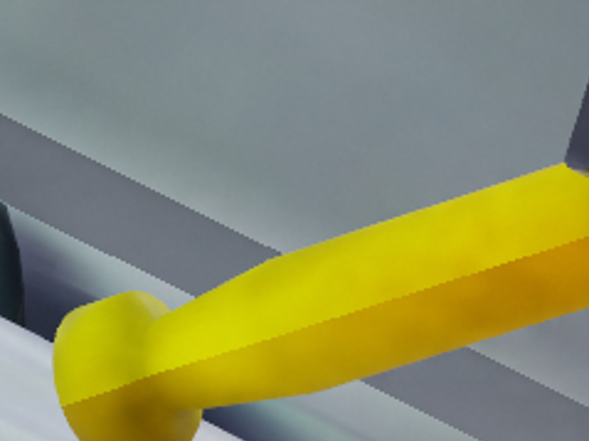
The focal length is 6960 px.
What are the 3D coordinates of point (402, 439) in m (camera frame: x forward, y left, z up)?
(1.377, -0.021, -0.043)

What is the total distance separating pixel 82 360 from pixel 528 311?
0.136 feet

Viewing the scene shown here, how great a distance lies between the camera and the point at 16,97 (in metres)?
1.39

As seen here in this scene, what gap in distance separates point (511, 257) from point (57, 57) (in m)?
0.83

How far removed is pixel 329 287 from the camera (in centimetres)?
56.2

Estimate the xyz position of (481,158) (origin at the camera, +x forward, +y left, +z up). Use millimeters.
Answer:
(1355, -36, 12)

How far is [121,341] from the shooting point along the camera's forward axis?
0.57m

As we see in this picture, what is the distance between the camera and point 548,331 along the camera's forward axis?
137.0 cm

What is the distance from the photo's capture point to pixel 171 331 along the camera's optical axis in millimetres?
573

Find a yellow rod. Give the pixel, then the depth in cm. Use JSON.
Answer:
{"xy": [393, 319], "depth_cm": 55.9}

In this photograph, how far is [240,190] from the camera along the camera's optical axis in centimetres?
138.1

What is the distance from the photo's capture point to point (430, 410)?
1379mm

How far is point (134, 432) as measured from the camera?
57.5 cm

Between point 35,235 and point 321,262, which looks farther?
point 35,235

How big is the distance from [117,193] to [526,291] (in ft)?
2.75
